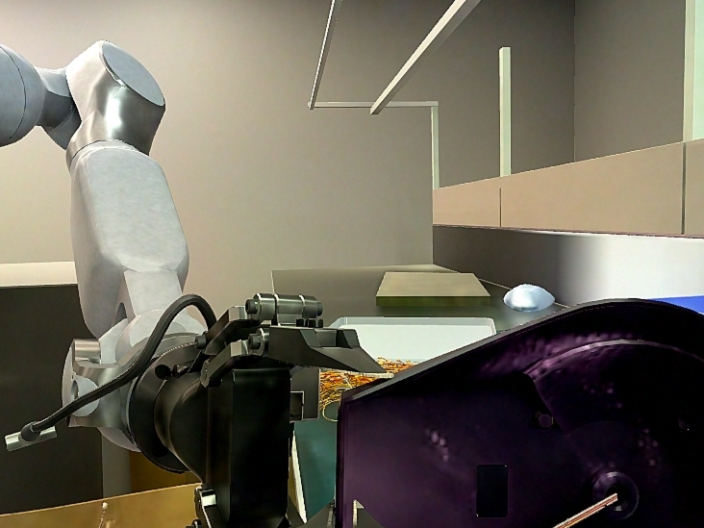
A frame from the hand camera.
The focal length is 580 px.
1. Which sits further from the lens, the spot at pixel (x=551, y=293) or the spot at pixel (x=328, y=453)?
the spot at pixel (x=551, y=293)
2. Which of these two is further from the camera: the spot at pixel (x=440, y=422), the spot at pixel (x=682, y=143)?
the spot at pixel (x=682, y=143)
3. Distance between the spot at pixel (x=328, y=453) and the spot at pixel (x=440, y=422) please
about 53.6 centimeters
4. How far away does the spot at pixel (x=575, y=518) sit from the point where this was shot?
about 16.6 centimeters
